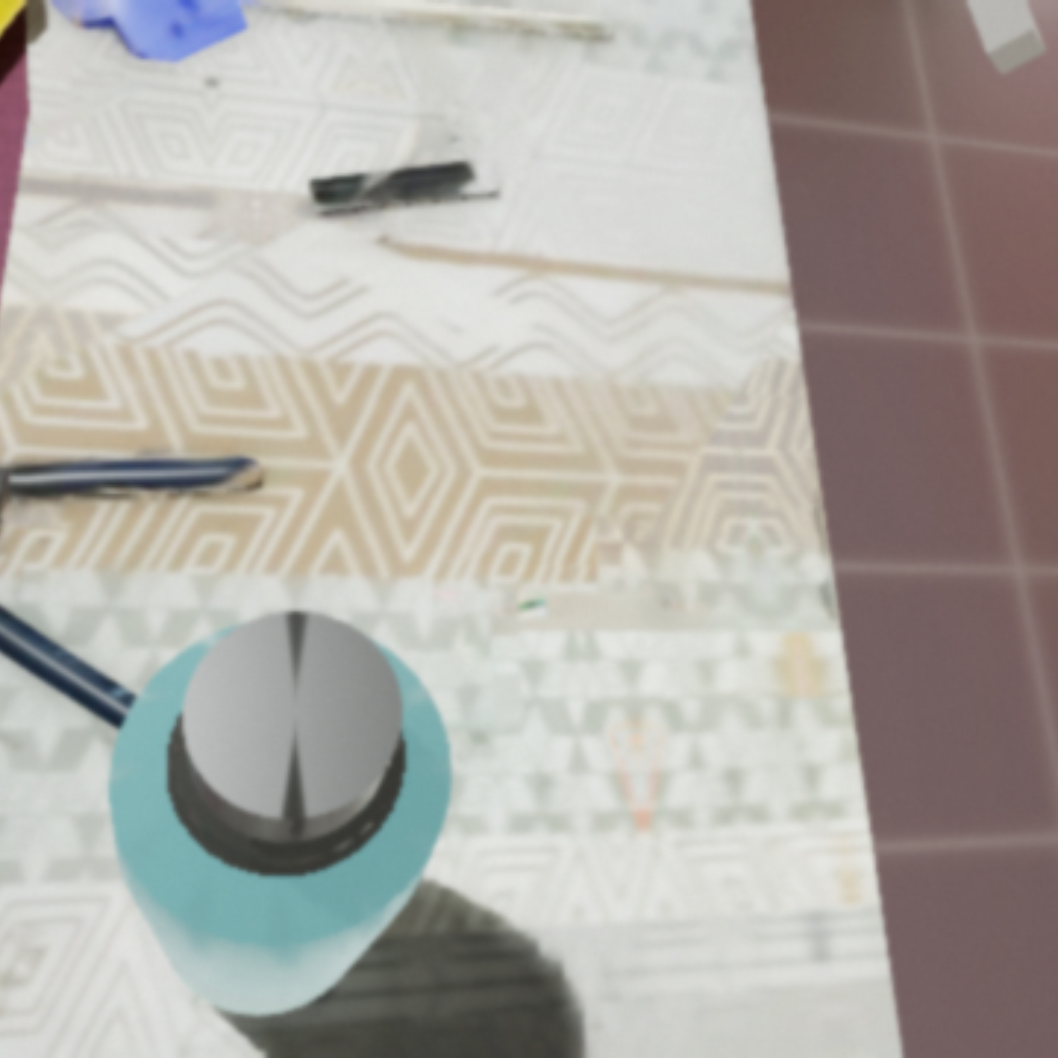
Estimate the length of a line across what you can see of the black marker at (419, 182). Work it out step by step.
Actual size ~ 9.9 cm
Edge pixels: (308, 195), (496, 174)
Size in the image = sqrt((496 - 308)**2 + (195 - 174)**2) = 189 px
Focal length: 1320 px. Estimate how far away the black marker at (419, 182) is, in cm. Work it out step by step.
Distance = focal length * actual size / size in the image = 1320 * 9.9 / 189 = 69.1 cm
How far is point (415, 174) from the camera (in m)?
0.691
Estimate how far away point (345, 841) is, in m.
0.283
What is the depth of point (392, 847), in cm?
30.2
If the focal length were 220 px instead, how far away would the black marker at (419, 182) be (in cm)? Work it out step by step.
Distance = focal length * actual size / size in the image = 220 * 9.9 / 189 = 11.5 cm
